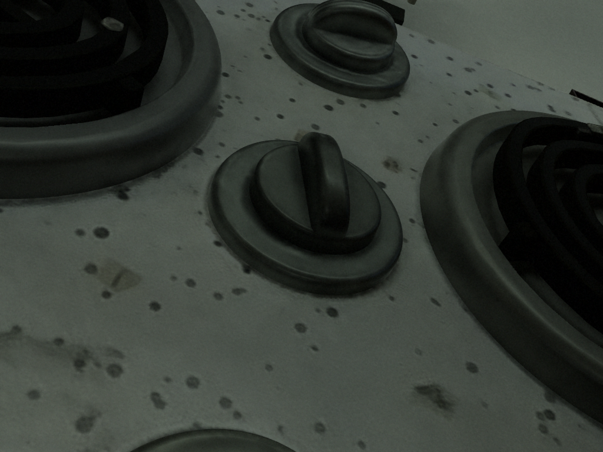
<question>Looking at this photo, what's the depth of the hob knob at pixel (347, 35)? In inches, please.</question>
<answer>9.9 inches or so.</answer>
<question>Looking at this photo, what's the depth of the spot at (242, 363)? In inches, please.</question>
<answer>5.9 inches or so.</answer>
<question>Looking at this photo, what's the depth of the spot at (264, 31)? In inches, please.</question>
<answer>10.0 inches or so.</answer>
<question>Looking at this photo, what's the depth of the spot at (318, 411)? In inches, please.</question>
<answer>5.8 inches or so.</answer>
